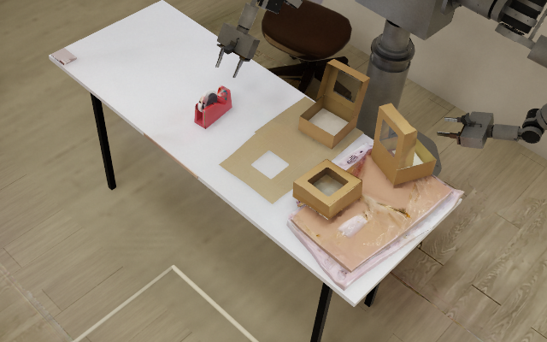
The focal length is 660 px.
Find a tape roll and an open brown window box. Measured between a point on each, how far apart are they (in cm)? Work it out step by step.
Tape roll: pixel (212, 98), depth ≈ 240.3 cm
Open brown window box: pixel (341, 79), depth ≈ 241.4 cm
Offset across the image ≈ 47.9 cm
Depth offset = 241.4 - 240.3 = 1.1 cm
Straight-line distance = sqrt(offset across the image^2 + depth offset^2) = sqrt(47.9^2 + 1.1^2) = 47.9 cm
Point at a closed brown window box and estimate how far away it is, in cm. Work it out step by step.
Position in the image: (333, 187)
Edges: (304, 173), (350, 203)
Span in the image = sqrt((350 - 304)^2 + (203 - 173)^2) = 55 px
True span ≈ 17.9 cm
Depth = focal length * true span / span in the image = 660 * 17.9 / 55 = 214.8 cm
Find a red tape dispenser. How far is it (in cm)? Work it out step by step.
Position in the image: (214, 109)
Edges: (194, 122), (230, 92)
Span in the image = sqrt((230 - 194)^2 + (122 - 92)^2) = 47 px
True span ≈ 17.6 cm
Depth = focal length * true span / span in the image = 660 * 17.6 / 47 = 247.1 cm
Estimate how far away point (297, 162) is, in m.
2.35
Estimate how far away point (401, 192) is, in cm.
223.9
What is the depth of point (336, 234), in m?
2.10
